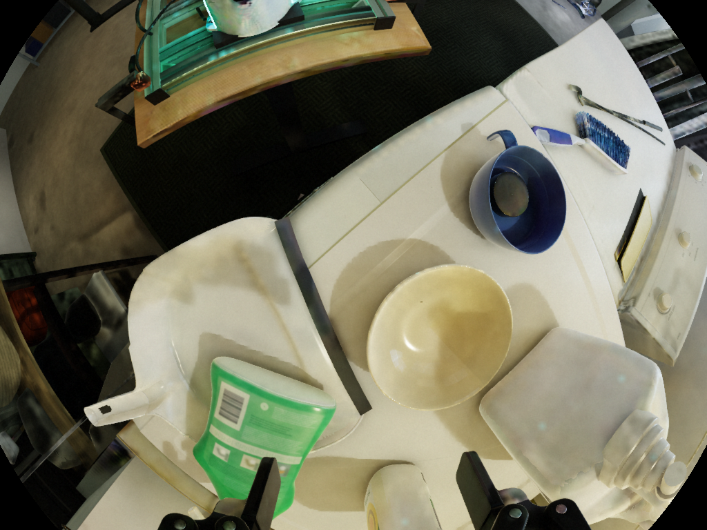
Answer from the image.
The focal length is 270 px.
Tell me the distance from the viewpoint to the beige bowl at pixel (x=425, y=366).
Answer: The camera is 26.9 centimetres from the beige bowl at pixel (x=425, y=366).
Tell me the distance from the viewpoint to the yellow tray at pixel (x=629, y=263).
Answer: The camera is 39.1 centimetres from the yellow tray at pixel (x=629, y=263).
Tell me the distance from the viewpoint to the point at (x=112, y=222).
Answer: The camera is 116.7 centimetres from the point at (x=112, y=222).
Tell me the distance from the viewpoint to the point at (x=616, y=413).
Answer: The camera is 12.8 centimetres from the point at (x=616, y=413).
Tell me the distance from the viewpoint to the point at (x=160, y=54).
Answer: The camera is 33.2 centimetres from the point at (x=160, y=54).
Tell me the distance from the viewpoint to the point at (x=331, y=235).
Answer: The camera is 25.8 centimetres from the point at (x=331, y=235).
